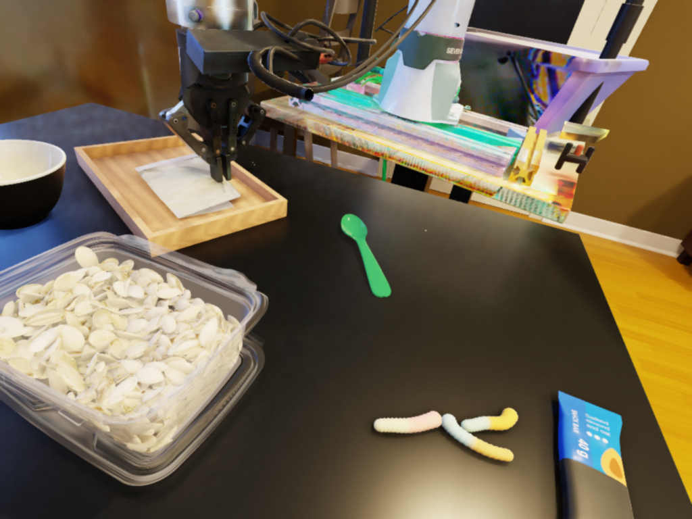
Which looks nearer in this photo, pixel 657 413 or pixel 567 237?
pixel 567 237

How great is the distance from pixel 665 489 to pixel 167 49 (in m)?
2.07

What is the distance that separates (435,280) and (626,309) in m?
1.75

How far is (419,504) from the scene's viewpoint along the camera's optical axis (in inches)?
9.81

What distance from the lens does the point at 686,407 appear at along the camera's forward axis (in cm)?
130.5

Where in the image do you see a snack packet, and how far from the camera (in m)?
[582,433], 0.294 m

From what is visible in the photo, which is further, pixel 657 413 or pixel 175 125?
pixel 657 413

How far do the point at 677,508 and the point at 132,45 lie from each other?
6.396 ft

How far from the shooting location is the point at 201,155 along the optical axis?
463 millimetres

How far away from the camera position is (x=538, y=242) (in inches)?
22.23

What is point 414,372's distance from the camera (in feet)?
1.10

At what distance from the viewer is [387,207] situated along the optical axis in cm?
58.2

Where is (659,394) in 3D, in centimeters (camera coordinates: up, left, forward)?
(-48.4, -112.5, 133.7)

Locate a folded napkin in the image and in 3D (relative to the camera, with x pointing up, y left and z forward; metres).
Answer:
[169,179], at (0.109, 0.239, 0.505)

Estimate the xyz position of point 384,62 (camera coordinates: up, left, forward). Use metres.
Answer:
(1.138, -0.224, 2.150)

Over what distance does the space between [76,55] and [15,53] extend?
20.3 centimetres

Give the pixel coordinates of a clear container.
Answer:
[190, 270]

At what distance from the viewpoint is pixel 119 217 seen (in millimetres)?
458

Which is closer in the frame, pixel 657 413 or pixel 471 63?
pixel 471 63

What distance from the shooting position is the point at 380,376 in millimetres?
326

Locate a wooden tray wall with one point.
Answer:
(169, 140)
